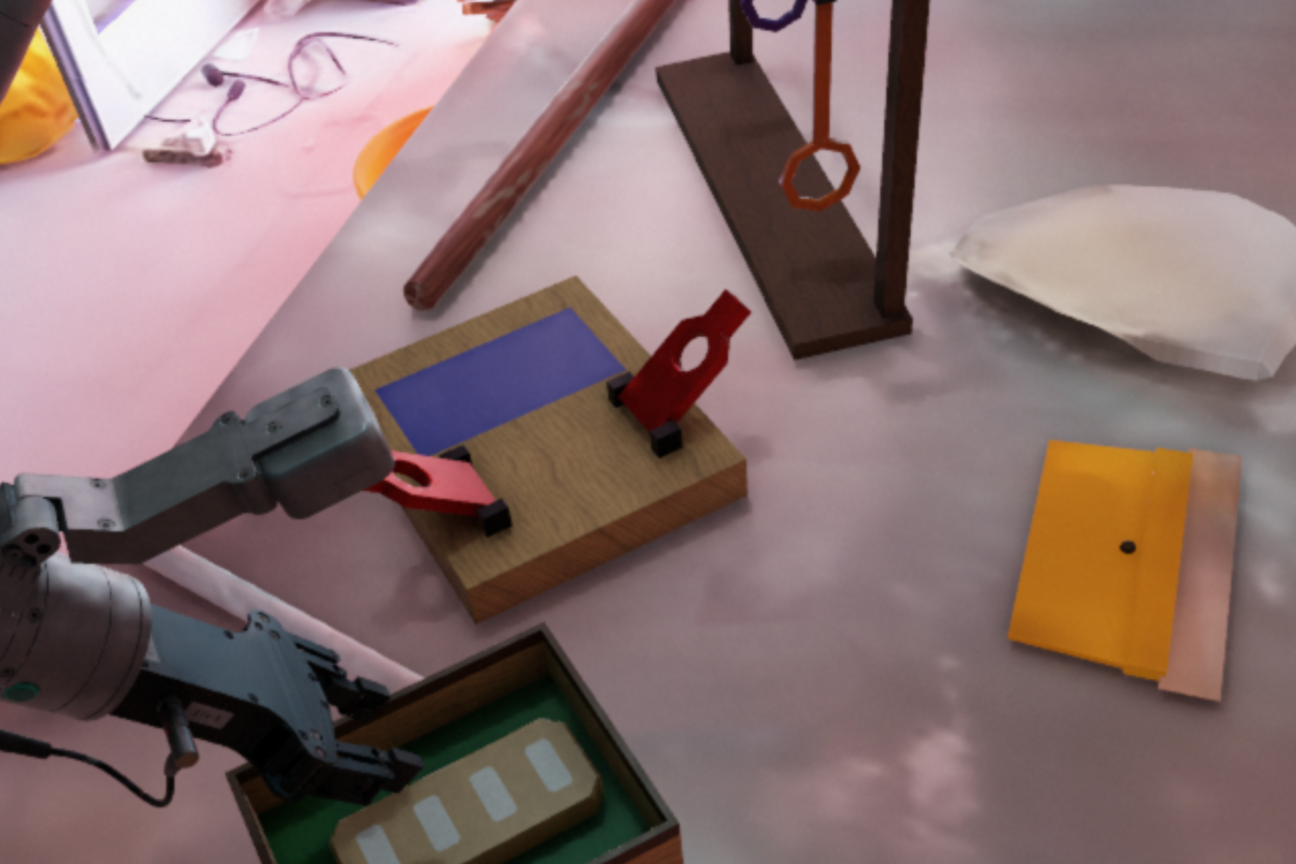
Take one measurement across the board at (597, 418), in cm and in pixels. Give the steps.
Actual size ≈ 22.7 cm
Edges: (398, 502), (725, 366)
Size in pixels = √((725 − 398)² + (502 − 366)²) = 354 px
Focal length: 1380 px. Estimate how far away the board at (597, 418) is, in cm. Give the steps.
Distance from the camera = focal length × actual size ÷ size in pixels = 1380 × 22.7 ÷ 354 = 88.5 cm
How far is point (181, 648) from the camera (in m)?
0.537
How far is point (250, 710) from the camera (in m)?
0.546
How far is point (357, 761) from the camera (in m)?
0.575
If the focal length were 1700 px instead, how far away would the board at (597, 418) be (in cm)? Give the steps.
Distance from the camera = focal length × actual size ÷ size in pixels = 1700 × 22.7 ÷ 354 = 109.0 cm
